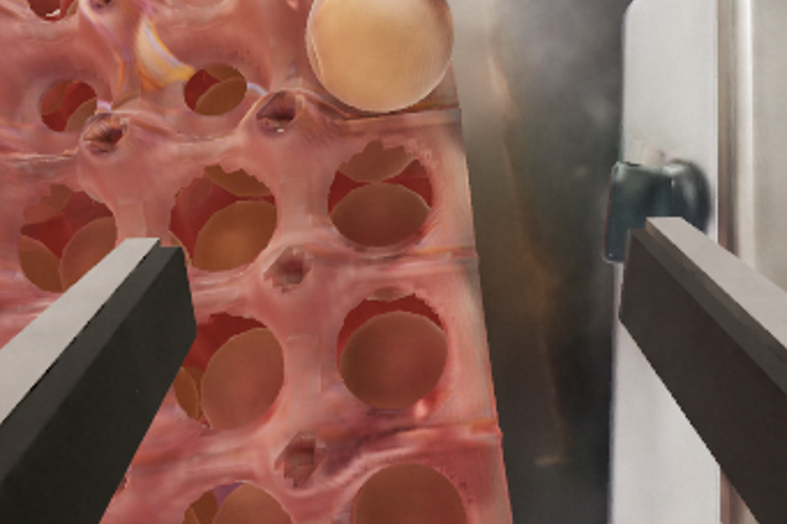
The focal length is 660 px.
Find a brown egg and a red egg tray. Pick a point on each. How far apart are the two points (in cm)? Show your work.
Brown egg: pixel (370, 47), depth ≈ 17.4 cm
Red egg tray: pixel (455, 428), depth ≈ 17.9 cm
Offset across the image ≈ 10.5 cm
Depth offset = 17.9 - 17.4 = 0.5 cm
Straight-line distance = sqrt(offset across the image^2 + depth offset^2) = sqrt(10.5^2 + 0.5^2) = 10.5 cm
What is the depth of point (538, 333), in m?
0.321
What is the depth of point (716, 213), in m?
0.236
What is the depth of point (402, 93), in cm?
18.5
